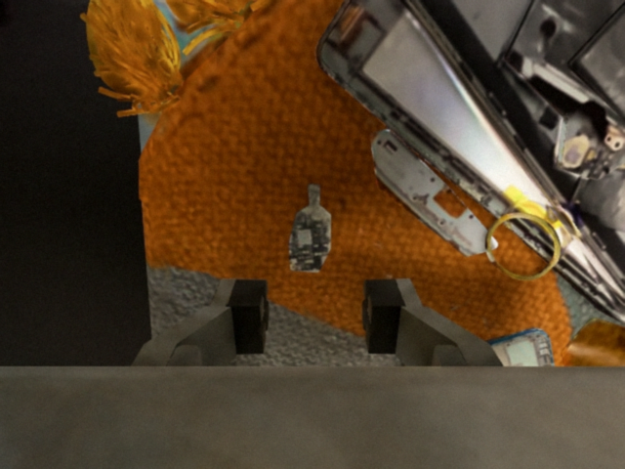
Input: What's the front-to-back distance from pixel (608, 382) to the yellow rubber band near (552, 232), relative to the camera?
Output: Looks like 66mm.
Input: What is the distance between the small circuit board near (305, 257) and the light grey bracket near (421, 198), measured point to point?
Output: Straight line: 50mm.
Input: If I'm looking through this camera, how far away is the small circuit board near (305, 257)?
Output: That's 146mm.
